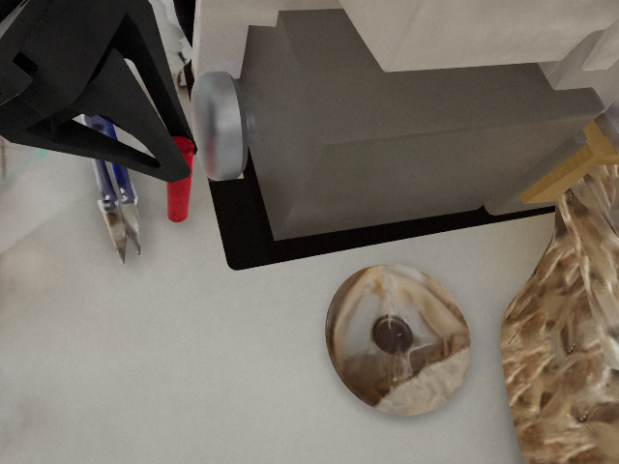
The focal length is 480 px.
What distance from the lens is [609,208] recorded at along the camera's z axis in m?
0.292

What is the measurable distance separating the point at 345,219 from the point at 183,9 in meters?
0.208

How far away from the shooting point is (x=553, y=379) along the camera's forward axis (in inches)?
10.23

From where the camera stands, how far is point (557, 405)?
0.842 ft

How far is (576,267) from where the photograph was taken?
252 mm

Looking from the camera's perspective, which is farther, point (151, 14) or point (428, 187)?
point (428, 187)

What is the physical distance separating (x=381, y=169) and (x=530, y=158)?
0.111m

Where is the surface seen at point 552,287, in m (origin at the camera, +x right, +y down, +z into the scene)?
(0.136, 0.031, 0.267)

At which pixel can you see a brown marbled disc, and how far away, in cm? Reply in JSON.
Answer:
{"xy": [412, 325], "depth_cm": 29.7}

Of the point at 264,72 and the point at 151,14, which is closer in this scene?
the point at 151,14

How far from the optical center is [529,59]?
24.5cm

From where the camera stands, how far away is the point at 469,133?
24.1 centimetres

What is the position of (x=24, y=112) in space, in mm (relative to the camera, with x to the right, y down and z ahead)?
(-113, -47, 189)

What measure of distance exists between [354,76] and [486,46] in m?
0.063

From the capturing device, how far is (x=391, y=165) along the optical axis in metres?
0.250

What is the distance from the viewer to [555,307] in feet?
0.863

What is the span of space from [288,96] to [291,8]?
0.044m

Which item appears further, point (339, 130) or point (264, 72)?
point (264, 72)

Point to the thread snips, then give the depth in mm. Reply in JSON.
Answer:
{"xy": [118, 235], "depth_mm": 271}
